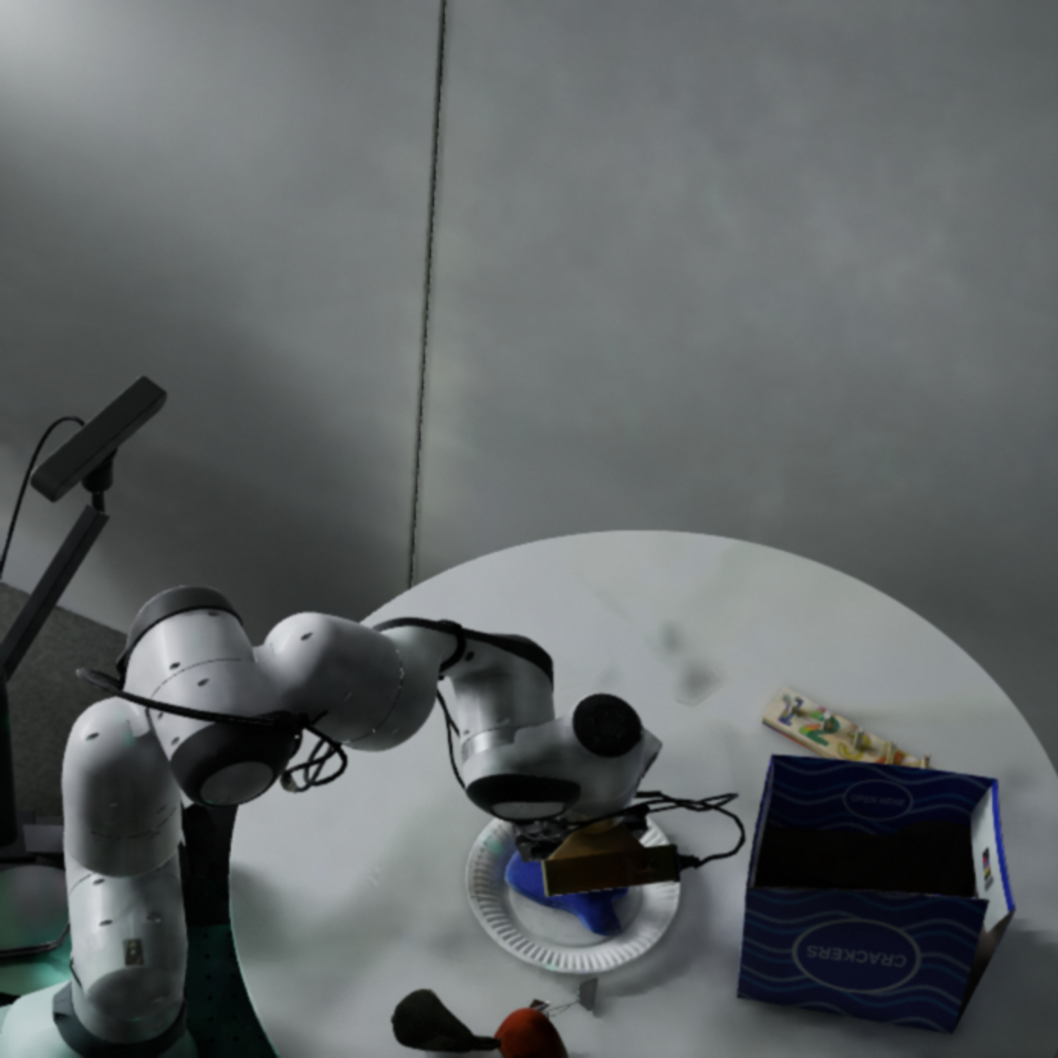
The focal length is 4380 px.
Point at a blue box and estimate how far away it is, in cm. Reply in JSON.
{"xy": [905, 864], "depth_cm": 461.5}
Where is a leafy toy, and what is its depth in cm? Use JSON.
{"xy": [419, 1031], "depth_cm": 442.1}
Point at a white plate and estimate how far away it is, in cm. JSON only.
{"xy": [558, 934], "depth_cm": 458.3}
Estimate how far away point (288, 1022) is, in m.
4.49
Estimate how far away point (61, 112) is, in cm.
525.6
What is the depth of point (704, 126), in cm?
480.9
